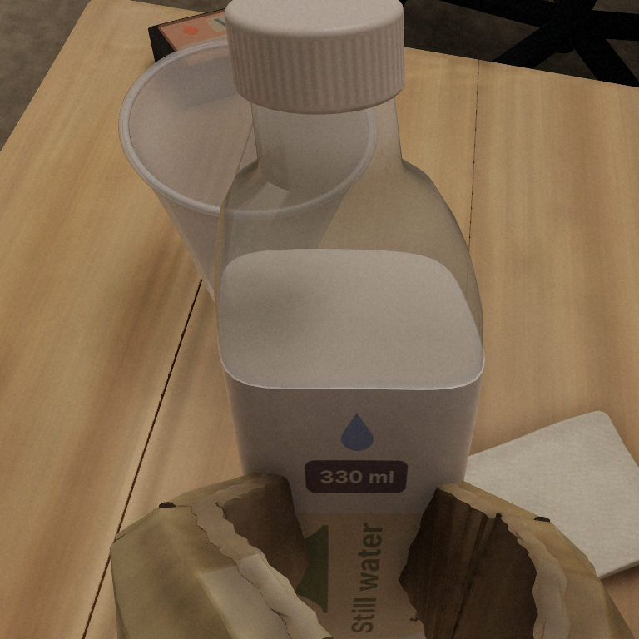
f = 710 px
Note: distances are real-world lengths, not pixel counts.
Find the distance between the point at 620,541 and the point at 118,365. Reply in plain English. Answer: That's roughly 10.2 in.
What depth would a depth sensor at the camera report for the point at 620,541? Reply in plain English. Answer: Approximately 12.7 in.
What's the depth to the point at 196,295? Reply in plain English. Answer: Approximately 16.0 in.
Distance of the point at 131,401 from the lens? Reply in plain English. Answer: Somewhere near 14.3 in.
Tell me the distance between the point at 265,16 and the point at 411,636. Reply in plain English. Answer: ~6.9 in
